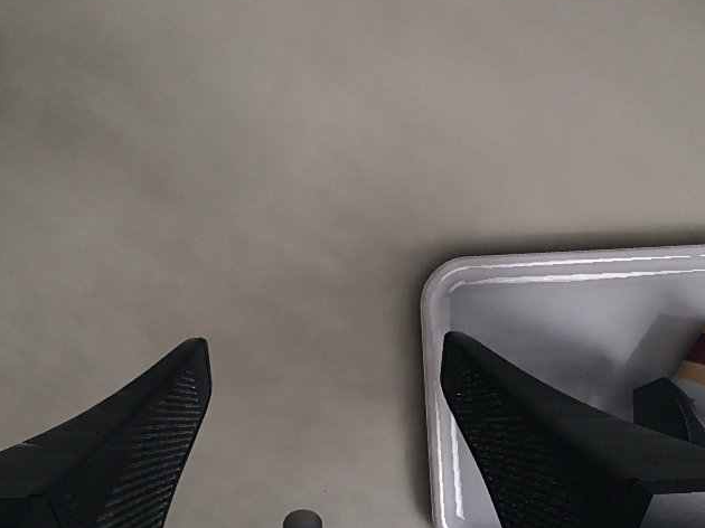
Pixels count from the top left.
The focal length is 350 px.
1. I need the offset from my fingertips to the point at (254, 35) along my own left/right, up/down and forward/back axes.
1.8 inches to the left, 5.4 inches up and 7.0 inches forward to get there.
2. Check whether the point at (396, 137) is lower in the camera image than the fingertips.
No.
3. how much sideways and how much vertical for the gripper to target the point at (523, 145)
Just 5.5 inches to the right and 2.5 inches up.
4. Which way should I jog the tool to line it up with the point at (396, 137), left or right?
I'm going with right.
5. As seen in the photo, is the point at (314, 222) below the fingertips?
No.
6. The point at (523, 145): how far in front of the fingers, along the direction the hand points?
5.8 inches more.
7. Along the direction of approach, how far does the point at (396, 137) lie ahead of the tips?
Something like 5.9 inches.
